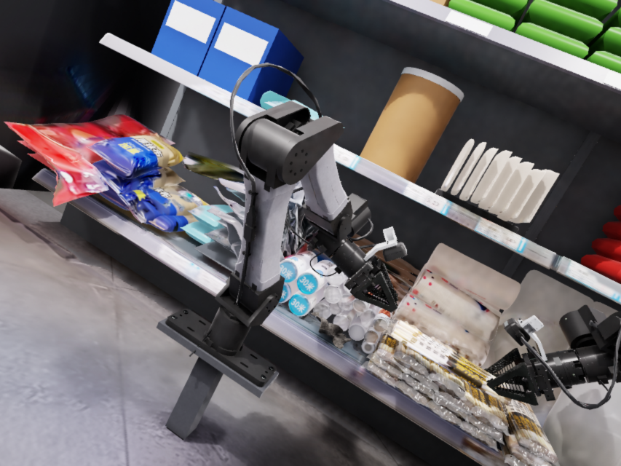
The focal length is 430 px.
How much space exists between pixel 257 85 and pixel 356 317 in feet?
2.208

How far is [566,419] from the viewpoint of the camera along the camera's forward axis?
0.931 metres

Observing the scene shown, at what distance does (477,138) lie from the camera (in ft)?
4.197

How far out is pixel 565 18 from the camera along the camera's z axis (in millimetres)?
923

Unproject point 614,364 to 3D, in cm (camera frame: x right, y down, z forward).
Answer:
(43.9, 19.0, 65.1)

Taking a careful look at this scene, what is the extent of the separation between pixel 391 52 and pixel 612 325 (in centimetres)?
95.1

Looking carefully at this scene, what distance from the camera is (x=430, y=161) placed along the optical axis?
4.320 feet

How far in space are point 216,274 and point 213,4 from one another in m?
0.732

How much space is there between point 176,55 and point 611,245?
122.9 centimetres

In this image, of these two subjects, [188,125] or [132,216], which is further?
[188,125]

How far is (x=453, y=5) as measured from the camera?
3.204 feet

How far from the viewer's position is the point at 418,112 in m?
1.060

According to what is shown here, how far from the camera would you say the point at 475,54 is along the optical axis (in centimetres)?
105.5

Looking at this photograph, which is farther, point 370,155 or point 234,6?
point 234,6

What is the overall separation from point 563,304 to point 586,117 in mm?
473

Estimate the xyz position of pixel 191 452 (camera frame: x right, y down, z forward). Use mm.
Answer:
(-204, 374, 733)

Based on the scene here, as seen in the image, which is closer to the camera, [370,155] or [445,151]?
[370,155]

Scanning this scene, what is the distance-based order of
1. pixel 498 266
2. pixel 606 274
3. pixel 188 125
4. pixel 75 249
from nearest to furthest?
pixel 606 274 → pixel 75 249 → pixel 498 266 → pixel 188 125

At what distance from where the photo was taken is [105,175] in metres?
1.061

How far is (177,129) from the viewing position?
152.6 cm

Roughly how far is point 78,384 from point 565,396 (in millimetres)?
975

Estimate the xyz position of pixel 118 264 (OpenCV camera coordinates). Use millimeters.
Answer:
(-553, 91, 1223)

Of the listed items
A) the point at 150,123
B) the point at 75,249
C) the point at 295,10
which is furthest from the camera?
the point at 150,123
